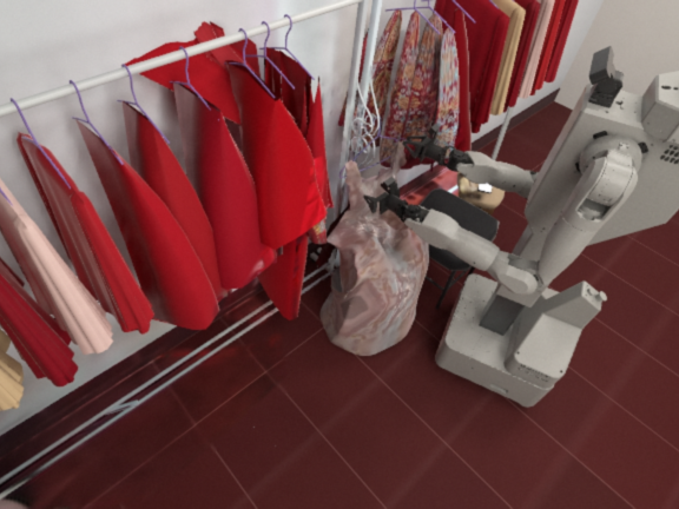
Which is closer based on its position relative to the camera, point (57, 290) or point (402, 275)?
point (57, 290)

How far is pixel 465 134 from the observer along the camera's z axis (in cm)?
209.9

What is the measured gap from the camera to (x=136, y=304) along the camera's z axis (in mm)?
1241

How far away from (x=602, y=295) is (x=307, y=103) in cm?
138.5

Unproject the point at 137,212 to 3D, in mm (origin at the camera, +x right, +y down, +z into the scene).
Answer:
(-554, -114, 1215)

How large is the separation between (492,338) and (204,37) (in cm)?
175.0

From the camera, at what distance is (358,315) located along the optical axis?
83.71 inches

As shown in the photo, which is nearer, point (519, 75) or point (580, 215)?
point (580, 215)

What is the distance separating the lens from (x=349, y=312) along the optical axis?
6.975ft

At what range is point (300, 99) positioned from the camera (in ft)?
5.003

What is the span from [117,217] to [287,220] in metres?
0.537

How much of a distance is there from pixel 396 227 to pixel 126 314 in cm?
125.3

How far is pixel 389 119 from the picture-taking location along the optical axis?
6.630 ft

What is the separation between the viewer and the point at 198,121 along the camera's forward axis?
1271mm

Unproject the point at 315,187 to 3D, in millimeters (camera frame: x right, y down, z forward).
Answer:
(-87, -234, 1597)

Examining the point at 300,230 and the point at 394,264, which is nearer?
the point at 300,230

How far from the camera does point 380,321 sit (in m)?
2.159
